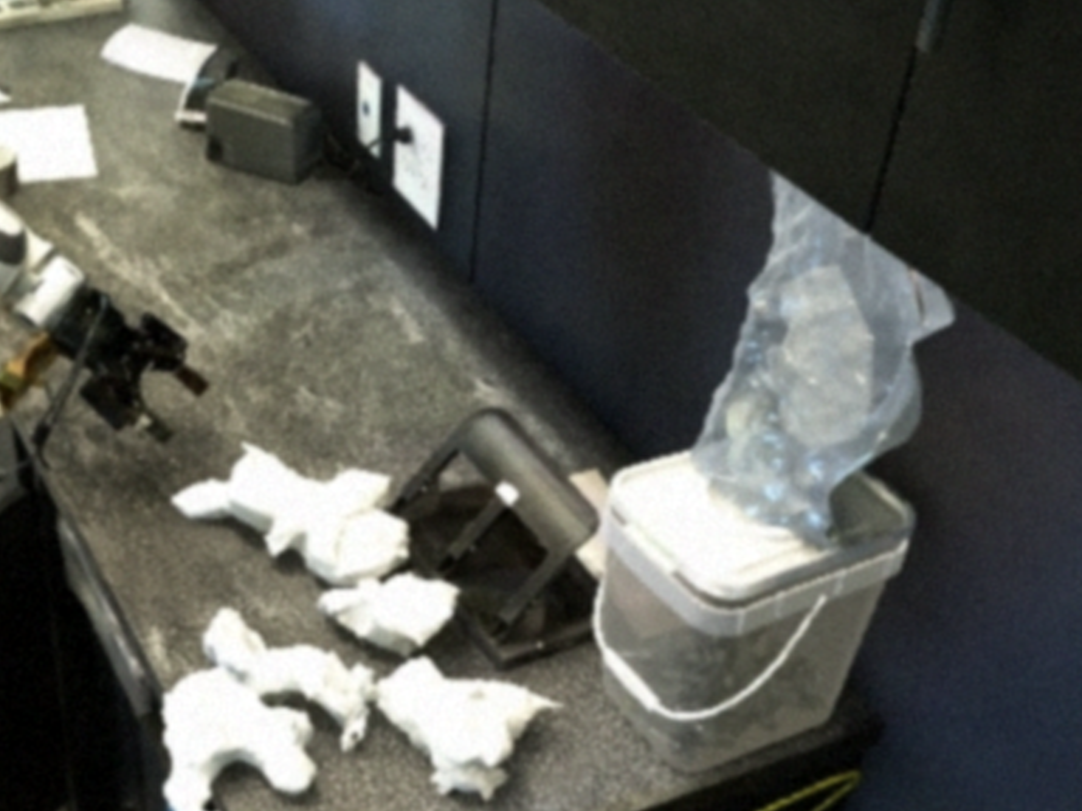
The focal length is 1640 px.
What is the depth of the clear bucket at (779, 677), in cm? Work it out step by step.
Real span ≈ 24.2 cm
Edges: (594, 627), (850, 664)
Apparent span = √((850 - 594)² + (664 - 627)²) = 259 px
Depth = focal length × real span / apparent span = 1640 × 24.2 / 259 = 153.2 cm
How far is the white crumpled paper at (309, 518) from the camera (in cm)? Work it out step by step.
Real span ≈ 26.4 cm
Edges: (183, 490), (408, 541)
Apparent span = √((408 - 183)² + (541 - 490)²) = 231 px
Depth = focal length × real span / apparent span = 1640 × 26.4 / 231 = 187.4 cm
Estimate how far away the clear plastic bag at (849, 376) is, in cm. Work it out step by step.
Real span ≈ 16.2 cm
Edges: (741, 339), (921, 402)
Apparent span = √((921 - 741)² + (402 - 339)²) = 191 px
Depth = focal length × real span / apparent span = 1640 × 16.2 / 191 = 139.1 cm
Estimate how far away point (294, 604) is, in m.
1.709
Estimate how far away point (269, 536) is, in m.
1.723
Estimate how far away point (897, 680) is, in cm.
158.3
